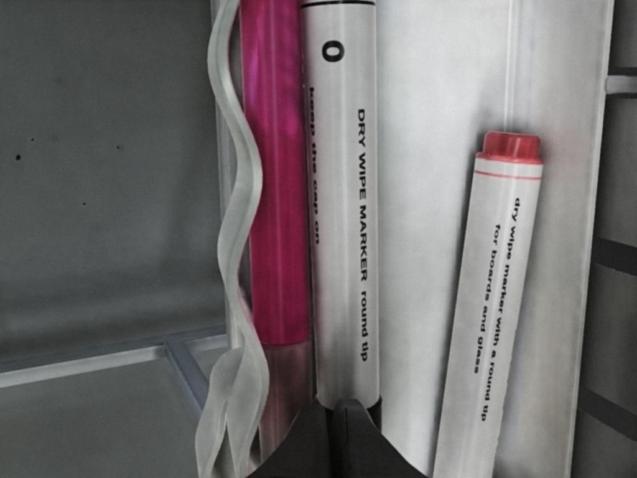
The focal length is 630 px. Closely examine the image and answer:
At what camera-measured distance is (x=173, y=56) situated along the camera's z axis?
0.750m

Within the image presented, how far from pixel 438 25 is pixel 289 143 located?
51mm

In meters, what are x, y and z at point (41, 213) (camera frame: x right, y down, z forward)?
(-0.319, -0.029, 0.728)

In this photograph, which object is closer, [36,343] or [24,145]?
[24,145]

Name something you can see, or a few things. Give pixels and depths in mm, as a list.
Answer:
- white marker [498, 239]: 157 mm

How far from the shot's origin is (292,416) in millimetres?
152

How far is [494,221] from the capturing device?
157 mm

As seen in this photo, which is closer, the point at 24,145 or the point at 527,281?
the point at 527,281

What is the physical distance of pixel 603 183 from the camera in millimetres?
150

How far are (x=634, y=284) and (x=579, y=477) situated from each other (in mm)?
57

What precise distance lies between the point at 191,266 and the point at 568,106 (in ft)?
2.314

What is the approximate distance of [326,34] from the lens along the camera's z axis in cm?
13.3

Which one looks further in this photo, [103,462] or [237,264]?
[103,462]

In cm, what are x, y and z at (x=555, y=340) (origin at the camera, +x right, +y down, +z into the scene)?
(6.1, 2.6, 16.3)

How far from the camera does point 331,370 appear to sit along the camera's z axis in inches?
6.02

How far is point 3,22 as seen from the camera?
2.200ft

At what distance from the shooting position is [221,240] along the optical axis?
143mm

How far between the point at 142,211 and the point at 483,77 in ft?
2.180
